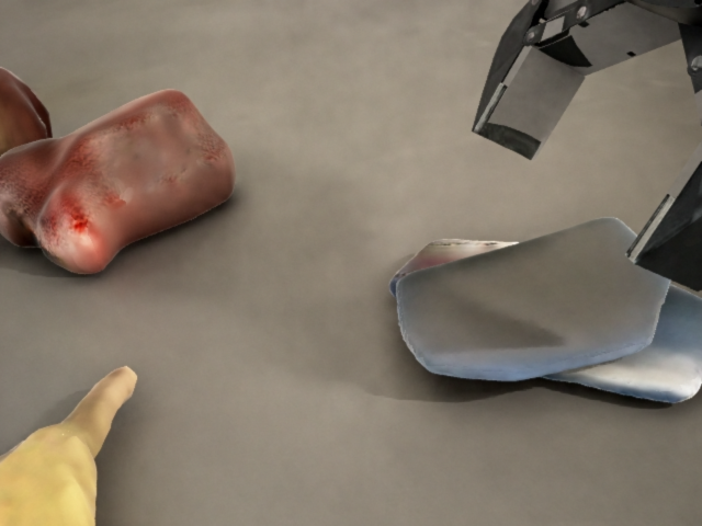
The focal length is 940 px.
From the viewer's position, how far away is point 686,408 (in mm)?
288

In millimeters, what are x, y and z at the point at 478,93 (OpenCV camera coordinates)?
(75, -99, 548)

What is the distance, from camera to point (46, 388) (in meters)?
0.346

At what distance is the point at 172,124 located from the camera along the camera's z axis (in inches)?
17.42

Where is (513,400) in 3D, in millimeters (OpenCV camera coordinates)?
(53, 44, 303)

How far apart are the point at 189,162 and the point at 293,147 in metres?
0.087

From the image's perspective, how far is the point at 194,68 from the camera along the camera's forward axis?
67.1 centimetres

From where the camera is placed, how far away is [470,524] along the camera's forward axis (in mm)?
259

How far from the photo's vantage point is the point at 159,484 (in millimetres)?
291

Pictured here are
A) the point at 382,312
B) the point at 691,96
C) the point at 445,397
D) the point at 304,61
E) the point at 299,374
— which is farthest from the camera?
the point at 304,61

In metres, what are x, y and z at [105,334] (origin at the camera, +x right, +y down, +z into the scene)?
(-0.098, 0.029, 0.373)

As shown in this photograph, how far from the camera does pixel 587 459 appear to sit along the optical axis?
0.275 m

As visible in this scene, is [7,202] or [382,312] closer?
[382,312]

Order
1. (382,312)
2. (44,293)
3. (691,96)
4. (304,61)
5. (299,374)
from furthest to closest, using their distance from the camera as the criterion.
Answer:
(304,61)
(691,96)
(44,293)
(382,312)
(299,374)

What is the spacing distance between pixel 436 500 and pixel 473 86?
1.126 ft

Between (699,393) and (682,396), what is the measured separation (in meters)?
0.012

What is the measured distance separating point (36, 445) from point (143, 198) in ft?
0.575

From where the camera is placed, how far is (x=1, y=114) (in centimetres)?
51.5

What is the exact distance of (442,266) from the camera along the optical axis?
350 millimetres

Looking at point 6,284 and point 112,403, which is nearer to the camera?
point 112,403

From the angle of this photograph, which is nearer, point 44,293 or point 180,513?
point 180,513

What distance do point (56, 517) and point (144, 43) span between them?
1.839ft

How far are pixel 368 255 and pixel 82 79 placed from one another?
1.234ft
